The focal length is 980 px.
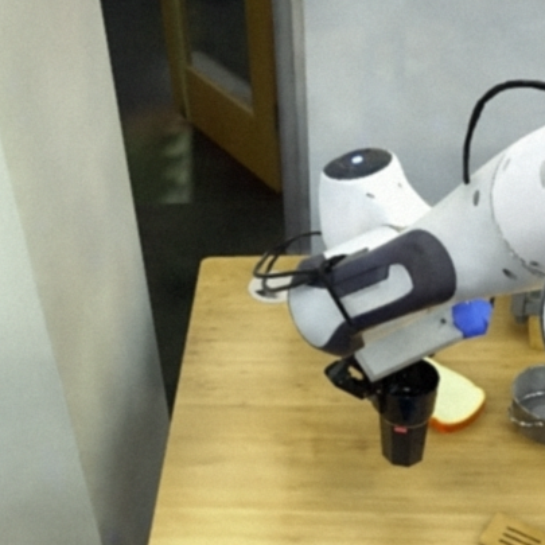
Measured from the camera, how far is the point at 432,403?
1.176 m

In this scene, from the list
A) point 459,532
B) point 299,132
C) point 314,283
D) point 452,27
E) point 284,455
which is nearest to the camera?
point 314,283

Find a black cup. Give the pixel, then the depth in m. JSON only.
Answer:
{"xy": [403, 407], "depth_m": 1.162}

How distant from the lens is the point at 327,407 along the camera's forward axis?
4.798ft

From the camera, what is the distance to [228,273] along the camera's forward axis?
5.743ft

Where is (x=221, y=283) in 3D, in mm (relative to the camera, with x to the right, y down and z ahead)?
(-91, 19, 1729)

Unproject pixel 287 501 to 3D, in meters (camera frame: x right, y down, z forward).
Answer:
(0.020, 0.310, 1.318)

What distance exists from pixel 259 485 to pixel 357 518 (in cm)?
14.5

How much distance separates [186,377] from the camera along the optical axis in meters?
1.532

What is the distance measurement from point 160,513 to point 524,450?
1.676 feet

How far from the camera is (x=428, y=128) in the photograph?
1.853 m

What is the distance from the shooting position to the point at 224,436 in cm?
142.2

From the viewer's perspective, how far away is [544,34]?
174.5 cm

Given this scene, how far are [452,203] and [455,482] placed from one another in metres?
0.694

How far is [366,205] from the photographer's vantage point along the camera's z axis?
94.9cm

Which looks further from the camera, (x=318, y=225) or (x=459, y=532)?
(x=318, y=225)

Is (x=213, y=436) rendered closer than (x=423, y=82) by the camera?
Yes

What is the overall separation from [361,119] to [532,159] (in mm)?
1211
